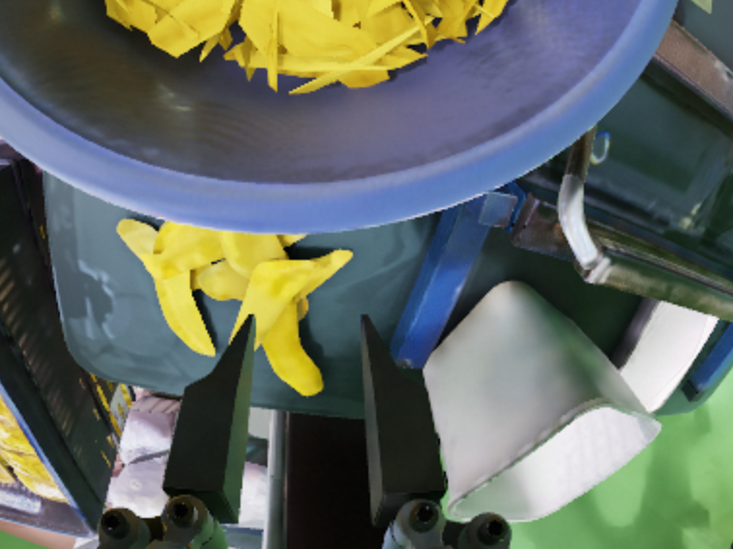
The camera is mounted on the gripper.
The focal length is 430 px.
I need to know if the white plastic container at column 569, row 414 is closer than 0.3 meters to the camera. Yes.
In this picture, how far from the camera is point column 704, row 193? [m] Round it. 0.30 meters.
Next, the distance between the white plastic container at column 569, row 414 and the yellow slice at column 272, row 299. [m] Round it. 0.19 meters.
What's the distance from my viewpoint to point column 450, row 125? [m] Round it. 0.13 meters.
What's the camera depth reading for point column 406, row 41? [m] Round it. 0.16 meters.
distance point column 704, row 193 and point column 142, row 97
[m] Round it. 0.42 meters.
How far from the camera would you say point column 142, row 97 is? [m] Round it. 0.12 meters.
